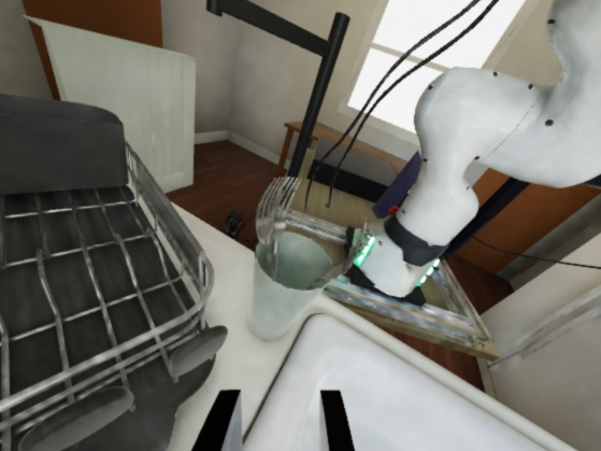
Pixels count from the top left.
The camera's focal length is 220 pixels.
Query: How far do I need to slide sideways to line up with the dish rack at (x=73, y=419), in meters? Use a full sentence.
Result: Measured sideways from the fingers, the position of the dish rack at (x=73, y=419) is 0.094 m left.
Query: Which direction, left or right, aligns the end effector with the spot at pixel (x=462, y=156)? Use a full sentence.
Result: To center on the spot at pixel (x=462, y=156), the arm must translate right.
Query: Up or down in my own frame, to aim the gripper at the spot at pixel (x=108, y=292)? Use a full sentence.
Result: To aim directly at the spot at pixel (x=108, y=292), the end effector must shift, in its own frame, down.
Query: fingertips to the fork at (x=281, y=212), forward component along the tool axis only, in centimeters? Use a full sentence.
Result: Counting only the direction the gripper points, the fork at (x=281, y=212) is ahead of the jaw tips by 18.8 cm.
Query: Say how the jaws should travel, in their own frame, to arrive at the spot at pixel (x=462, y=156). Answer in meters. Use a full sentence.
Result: The TCP reaches the spot at pixel (x=462, y=156) after a tool-frame translation of 0.256 m right, 0.161 m up and 0.260 m forward.
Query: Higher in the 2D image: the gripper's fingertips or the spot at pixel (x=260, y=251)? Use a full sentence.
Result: The spot at pixel (x=260, y=251) is higher in the 2D image.
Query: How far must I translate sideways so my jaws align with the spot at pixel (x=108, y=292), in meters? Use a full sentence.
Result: In the left-right direction, the spot at pixel (x=108, y=292) is displaced from the claw by 0.212 m left.
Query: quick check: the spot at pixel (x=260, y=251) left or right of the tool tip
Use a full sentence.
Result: The side of the gripper that the spot at pixel (x=260, y=251) is on is the left.
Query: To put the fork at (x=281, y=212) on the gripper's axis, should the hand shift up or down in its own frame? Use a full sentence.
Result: In the tool frame, pointing straight at the fork at (x=281, y=212) requires the gripper to move up.
